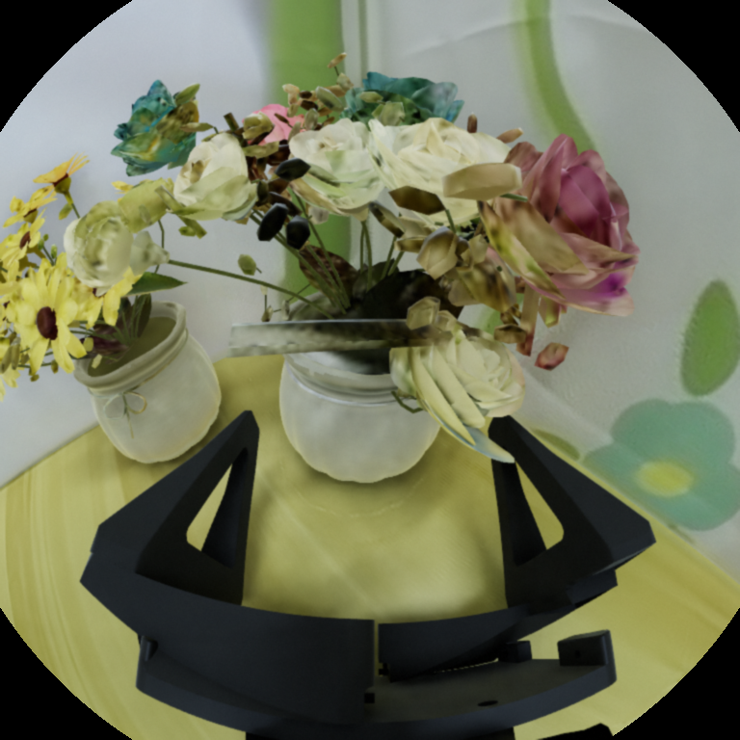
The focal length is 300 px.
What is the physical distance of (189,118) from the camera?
0.217 ft

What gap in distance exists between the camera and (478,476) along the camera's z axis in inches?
6.34

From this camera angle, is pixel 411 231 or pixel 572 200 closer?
pixel 572 200

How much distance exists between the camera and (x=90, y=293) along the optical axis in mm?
87

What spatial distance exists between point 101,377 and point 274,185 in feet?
0.42

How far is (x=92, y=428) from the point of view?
17.2 cm

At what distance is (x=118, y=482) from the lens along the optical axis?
0.14 m

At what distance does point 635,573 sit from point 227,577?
208 millimetres

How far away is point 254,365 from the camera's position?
23.5 cm

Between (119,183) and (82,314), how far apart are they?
7.4cm

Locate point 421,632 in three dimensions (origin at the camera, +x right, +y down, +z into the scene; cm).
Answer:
(1.6, 8.3, 6.9)

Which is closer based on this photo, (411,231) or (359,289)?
(411,231)

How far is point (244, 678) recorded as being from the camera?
0.03m

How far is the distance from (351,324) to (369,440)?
0.07m

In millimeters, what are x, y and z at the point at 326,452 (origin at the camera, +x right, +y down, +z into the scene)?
(-20, 38, 134)

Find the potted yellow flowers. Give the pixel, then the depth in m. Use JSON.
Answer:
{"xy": [143, 419], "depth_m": 0.132}

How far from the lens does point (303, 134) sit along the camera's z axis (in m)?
0.07

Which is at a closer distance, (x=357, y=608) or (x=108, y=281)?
(x=108, y=281)
